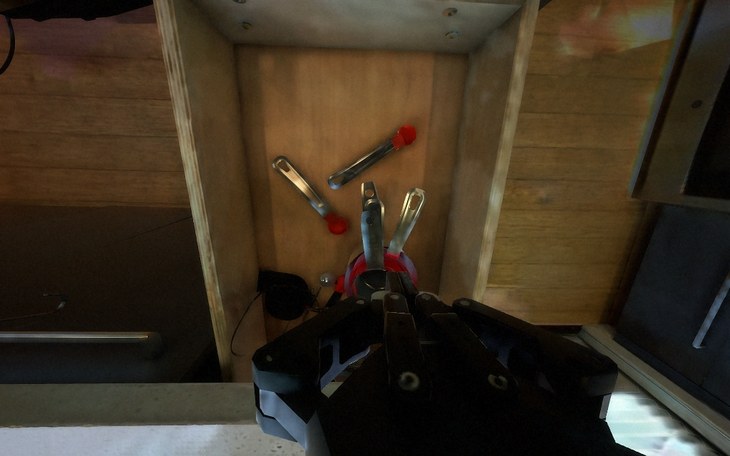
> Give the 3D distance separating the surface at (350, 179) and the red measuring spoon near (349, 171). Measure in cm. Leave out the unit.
1.0
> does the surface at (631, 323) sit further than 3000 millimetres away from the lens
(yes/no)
no
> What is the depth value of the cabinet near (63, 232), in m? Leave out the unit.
0.623
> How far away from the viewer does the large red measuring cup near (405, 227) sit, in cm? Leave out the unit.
24.4
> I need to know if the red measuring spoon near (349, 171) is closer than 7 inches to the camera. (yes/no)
no
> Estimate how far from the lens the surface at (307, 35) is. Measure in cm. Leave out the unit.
21.7
